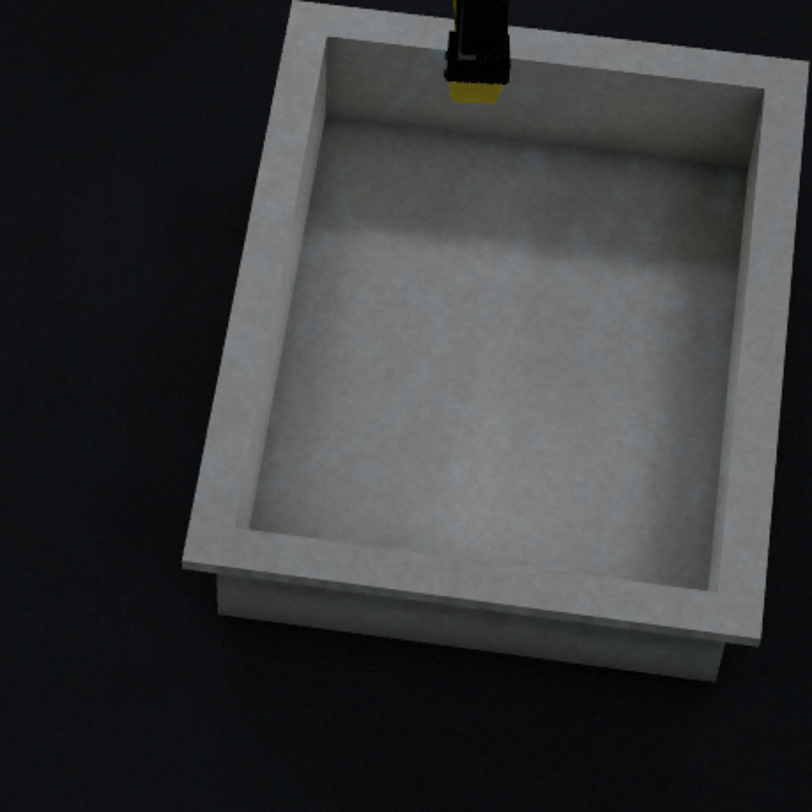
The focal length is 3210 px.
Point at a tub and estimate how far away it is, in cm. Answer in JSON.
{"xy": [381, 460], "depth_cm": 164.8}
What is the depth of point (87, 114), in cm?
177.6
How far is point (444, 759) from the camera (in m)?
1.562
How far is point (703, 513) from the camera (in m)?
1.630
